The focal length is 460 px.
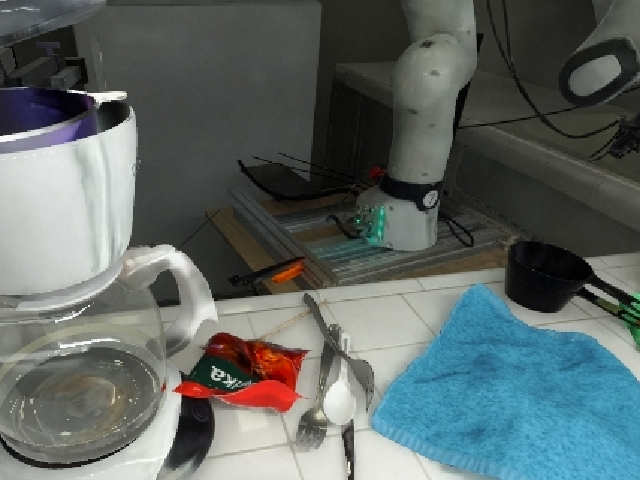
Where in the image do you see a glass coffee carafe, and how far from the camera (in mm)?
(38, 379), 266 mm

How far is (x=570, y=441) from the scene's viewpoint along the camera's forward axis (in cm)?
41.5

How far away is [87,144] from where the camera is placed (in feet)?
0.736

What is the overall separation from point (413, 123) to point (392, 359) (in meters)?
0.497

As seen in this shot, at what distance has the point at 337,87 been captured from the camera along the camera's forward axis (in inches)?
100.51

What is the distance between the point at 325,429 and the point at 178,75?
1.533m

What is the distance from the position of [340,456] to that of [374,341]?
0.181 meters

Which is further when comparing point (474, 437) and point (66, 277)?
point (474, 437)

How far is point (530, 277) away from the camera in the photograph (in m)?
0.641

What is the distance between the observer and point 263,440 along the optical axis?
0.420m

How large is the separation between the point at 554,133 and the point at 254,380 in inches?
58.62

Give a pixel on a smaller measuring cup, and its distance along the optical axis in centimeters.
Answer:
[548, 298], 64.2 centimeters

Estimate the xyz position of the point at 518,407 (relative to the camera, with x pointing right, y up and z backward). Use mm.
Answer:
(179, -159, -443)

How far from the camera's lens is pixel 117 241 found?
27.3 centimetres

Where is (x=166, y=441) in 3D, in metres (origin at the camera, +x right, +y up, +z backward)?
(-0.130, -0.170, -0.351)

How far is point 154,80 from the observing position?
1639 millimetres

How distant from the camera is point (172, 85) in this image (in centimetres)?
166.9

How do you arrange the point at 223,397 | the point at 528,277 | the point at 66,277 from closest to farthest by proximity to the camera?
the point at 66,277 → the point at 223,397 → the point at 528,277

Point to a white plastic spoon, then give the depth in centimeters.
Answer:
(338, 394), 48.1 centimeters
